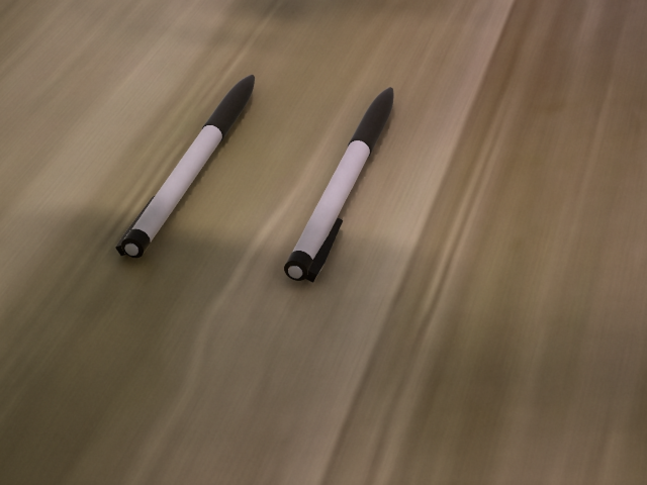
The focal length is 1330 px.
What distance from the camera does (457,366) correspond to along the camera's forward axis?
1.546 ft

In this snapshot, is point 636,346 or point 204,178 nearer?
point 636,346

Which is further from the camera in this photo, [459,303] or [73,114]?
[73,114]

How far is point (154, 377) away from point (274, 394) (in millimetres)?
46

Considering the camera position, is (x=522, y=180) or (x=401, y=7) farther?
(x=401, y=7)

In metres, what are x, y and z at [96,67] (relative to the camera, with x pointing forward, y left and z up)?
(0.681, 0.117, 0.090)

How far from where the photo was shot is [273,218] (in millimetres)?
556

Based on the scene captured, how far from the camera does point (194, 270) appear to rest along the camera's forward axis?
0.530 meters

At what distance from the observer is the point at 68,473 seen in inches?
17.41

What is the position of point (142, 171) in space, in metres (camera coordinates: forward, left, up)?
(0.595, 0.081, 0.032)

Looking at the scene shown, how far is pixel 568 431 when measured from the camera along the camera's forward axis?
440mm

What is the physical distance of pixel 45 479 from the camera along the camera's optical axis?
1.445 ft

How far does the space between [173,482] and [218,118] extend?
0.719ft

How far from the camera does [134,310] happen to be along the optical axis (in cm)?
51.2

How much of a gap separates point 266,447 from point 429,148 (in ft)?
0.644

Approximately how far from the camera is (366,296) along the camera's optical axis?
508 mm

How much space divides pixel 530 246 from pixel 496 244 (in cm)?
1.3
